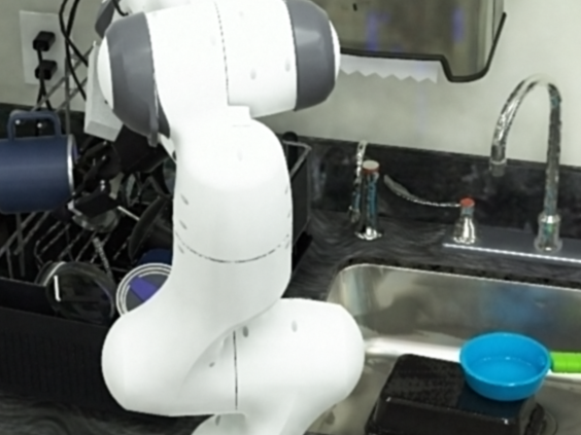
Query: For this image, determine the depth of the blue toy pan near (488,363). Give it in metres. Roughly is fine.
Result: around 2.9 meters
Query: The spot at pixel (194,305) or the dark blue drink container near (31,178), farther from camera?
Result: the dark blue drink container near (31,178)
Query: farther from camera: the spot at pixel (239,393) than the spot at pixel (77,381)? Return a boolean.
Result: false
Query: i need the depth for the spot at pixel (21,226)
Give it in metres. Roughly is fine.
Result: around 2.7 meters
Query: Length of the straight line joining the spot at pixel (239,393) and the spot at pixel (432,170)? Give it in metres. Roughly is fine.
Result: around 1.0 meters
Query: The spot at pixel (307,137) is how far from the camera? Give it in metres. Roughly is fine.
Result: around 3.0 meters
Query: In this picture, how far from the camera is the spot at pixel (432,170)? Give it in metres. Roughly is fine.
Result: around 3.0 meters
